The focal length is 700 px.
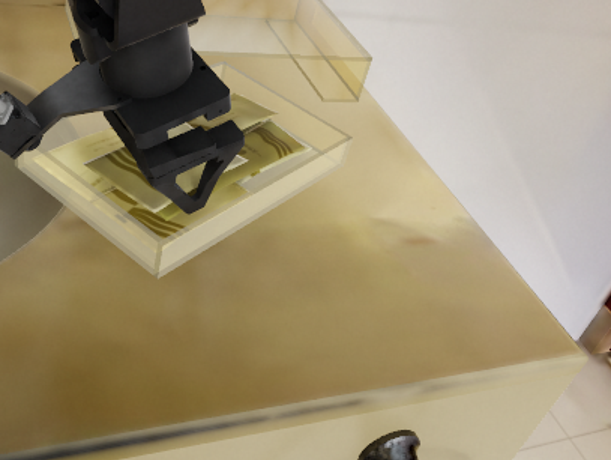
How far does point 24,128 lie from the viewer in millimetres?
398

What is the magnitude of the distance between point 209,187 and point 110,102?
0.095m

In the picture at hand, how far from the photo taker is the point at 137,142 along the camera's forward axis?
0.408 metres

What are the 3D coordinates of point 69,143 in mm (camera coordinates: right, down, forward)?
(-184, -67, 541)

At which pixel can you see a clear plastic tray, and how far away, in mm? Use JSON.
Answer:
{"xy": [125, 226], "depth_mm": 466}

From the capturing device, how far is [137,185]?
1.595 feet

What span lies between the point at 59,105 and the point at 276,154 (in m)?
0.209

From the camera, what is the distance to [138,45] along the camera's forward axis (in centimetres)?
38.9

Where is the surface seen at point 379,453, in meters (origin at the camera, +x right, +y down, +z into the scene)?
(0.049, 0.150, 0.479)

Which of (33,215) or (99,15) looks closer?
(99,15)

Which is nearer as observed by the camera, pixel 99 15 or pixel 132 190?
pixel 99 15

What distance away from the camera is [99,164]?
1.635 feet

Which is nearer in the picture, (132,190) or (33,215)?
(132,190)

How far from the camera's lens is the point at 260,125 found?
610 millimetres

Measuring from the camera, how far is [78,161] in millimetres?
524

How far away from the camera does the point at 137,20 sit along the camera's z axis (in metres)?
0.363

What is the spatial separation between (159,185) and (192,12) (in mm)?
105

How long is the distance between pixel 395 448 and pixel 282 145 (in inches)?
10.17
